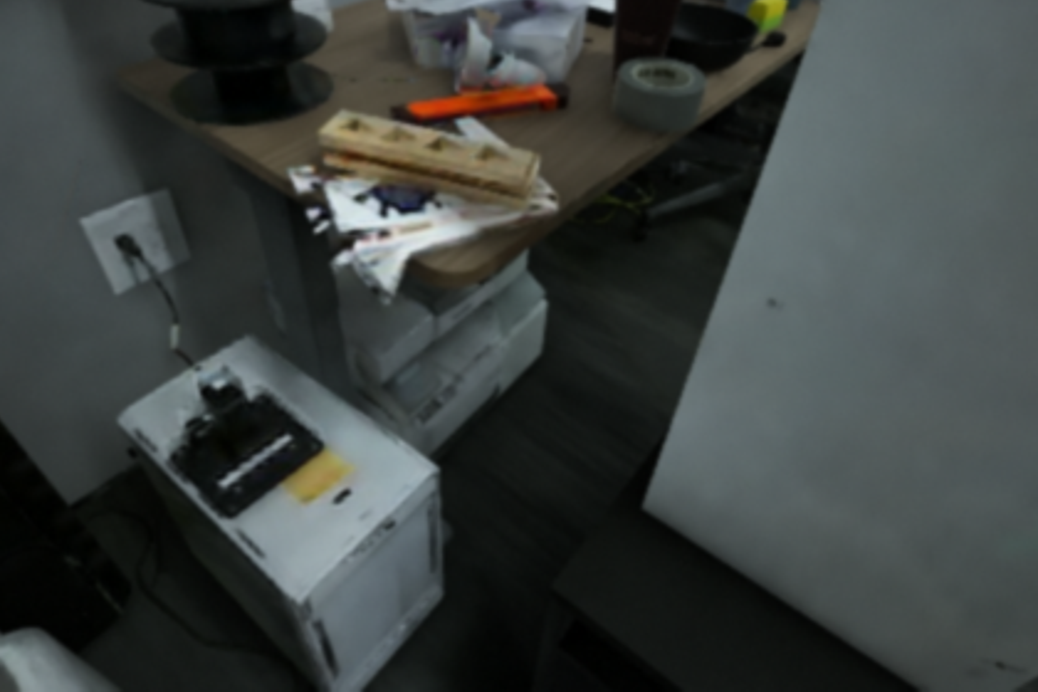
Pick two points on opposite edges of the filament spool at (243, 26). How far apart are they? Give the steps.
Physical size ≈ 19.4 cm
Opposite edges: (155, 31), (321, 22)
Size in pixels = sqrt((321 - 155)^2 + (31 - 22)^2) = 166 px
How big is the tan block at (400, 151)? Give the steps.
Physical size ≈ 23.0 cm
Opposite edges: (319, 131), (536, 185)
Size in pixels = sqrt((536 - 319)^2 + (185 - 131)^2) = 224 px
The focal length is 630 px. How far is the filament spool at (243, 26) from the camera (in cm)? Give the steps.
Distance = focal length * physical size / size in pixels = 630 * 19.4 / 166 = 73.6 cm
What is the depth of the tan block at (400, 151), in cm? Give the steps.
Distance = focal length * physical size / size in pixels = 630 * 23.0 / 224 = 64.7 cm
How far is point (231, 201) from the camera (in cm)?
109.2
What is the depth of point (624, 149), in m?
0.732
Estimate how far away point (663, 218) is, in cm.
190.1
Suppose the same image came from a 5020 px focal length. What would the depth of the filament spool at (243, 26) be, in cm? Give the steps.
Distance = focal length * physical size / size in pixels = 5020 * 19.4 / 166 = 586.7 cm
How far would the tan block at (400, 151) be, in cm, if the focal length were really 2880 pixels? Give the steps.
Distance = focal length * physical size / size in pixels = 2880 * 23.0 / 224 = 295.7 cm
